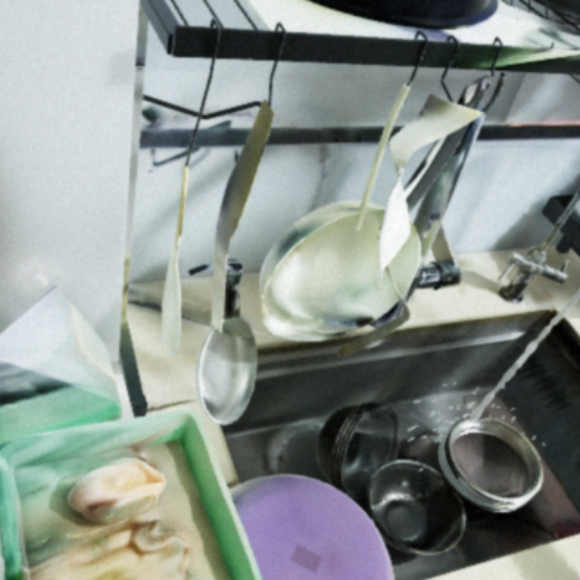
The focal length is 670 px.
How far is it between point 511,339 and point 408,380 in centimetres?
19.0

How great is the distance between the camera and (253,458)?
1044 millimetres

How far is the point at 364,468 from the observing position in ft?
3.489

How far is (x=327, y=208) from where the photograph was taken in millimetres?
589

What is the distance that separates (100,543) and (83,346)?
16.4cm

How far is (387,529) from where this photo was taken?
1006mm

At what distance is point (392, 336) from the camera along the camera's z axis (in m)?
1.026

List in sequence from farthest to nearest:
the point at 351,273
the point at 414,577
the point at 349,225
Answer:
the point at 414,577 → the point at 351,273 → the point at 349,225

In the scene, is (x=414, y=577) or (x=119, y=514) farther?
(x=414, y=577)

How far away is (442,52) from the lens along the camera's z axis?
0.494m

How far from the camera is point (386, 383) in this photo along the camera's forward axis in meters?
1.111

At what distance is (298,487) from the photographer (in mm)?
644

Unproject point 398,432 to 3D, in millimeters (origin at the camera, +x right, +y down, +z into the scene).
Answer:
(172, 226, 1056)

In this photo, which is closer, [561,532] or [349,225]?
[349,225]

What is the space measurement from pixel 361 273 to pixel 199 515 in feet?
1.007

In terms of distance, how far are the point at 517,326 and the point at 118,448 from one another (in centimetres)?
81.4

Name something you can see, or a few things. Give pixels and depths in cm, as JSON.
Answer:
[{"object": "hanging scoop", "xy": [329, 252], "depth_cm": 64.9}, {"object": "hanging cream utensil", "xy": [170, 336], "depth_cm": 59.5}, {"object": "metal bowl", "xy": [420, 498], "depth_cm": 105.1}, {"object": "hanging steel ladle", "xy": [212, 374], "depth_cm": 66.9}, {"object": "steel tap", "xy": [530, 265], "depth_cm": 105.2}]

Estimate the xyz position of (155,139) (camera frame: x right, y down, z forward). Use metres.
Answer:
(-0.156, -0.174, 0.774)
